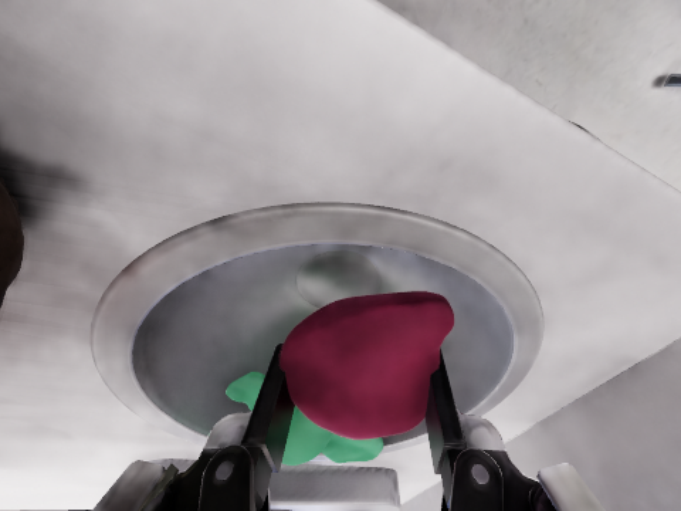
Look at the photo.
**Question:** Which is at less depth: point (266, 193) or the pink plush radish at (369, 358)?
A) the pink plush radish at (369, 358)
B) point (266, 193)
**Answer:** B) point (266, 193)

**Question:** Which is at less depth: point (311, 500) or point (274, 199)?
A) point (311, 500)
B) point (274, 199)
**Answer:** B) point (274, 199)

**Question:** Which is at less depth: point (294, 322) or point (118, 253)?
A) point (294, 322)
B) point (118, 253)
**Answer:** B) point (118, 253)

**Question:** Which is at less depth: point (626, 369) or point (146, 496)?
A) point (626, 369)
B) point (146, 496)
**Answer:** B) point (146, 496)

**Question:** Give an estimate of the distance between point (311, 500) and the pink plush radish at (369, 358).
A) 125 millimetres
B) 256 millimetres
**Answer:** A) 125 millimetres

